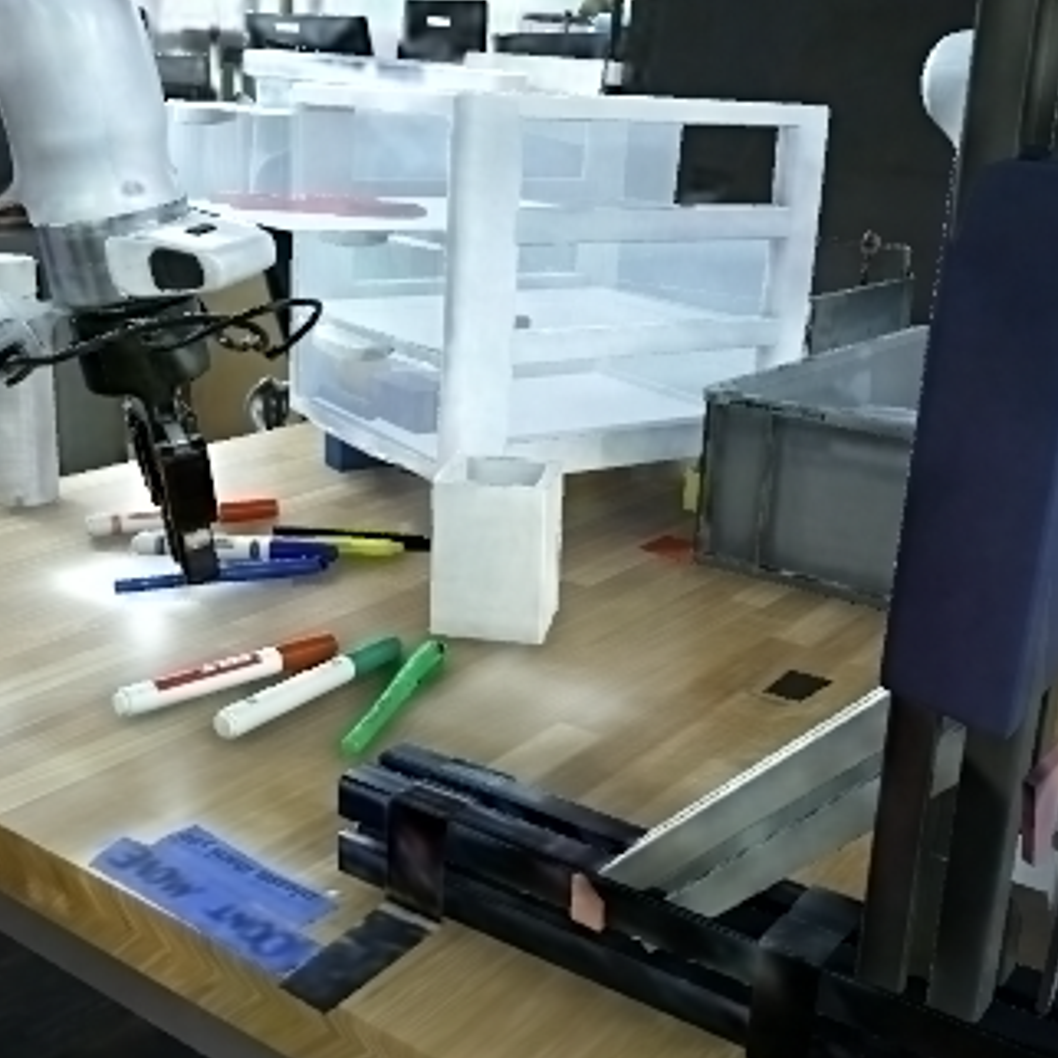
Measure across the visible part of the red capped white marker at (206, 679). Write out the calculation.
Real size ≈ 9.4 cm
Endpoints: (115, 705), (282, 659)
Size in pixels = √((282 − 115)² + (705 − 659)²) = 173 px
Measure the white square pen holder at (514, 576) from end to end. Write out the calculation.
Real size ≈ 11.4 cm
Endpoints: (491, 640), (499, 456)
Size in pixels = √((499 − 491)² + (640 − 456)²) = 184 px
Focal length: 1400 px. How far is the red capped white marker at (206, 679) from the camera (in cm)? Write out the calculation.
Depth = focal length × real size / size in pixels = 1400 × 9.4 / 173 = 76.1 cm
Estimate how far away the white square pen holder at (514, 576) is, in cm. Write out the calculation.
Depth = focal length × real size / size in pixels = 1400 × 11.4 / 184 = 86.7 cm
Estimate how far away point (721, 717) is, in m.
0.732
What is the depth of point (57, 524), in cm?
100.0
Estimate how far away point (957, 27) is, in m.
1.796
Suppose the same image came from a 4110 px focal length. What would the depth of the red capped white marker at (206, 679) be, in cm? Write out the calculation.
Depth = focal length × real size / size in pixels = 4110 × 9.4 / 173 = 223.3 cm
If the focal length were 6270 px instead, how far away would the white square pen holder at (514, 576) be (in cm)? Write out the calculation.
Depth = focal length × real size / size in pixels = 6270 × 11.4 / 184 = 388.5 cm
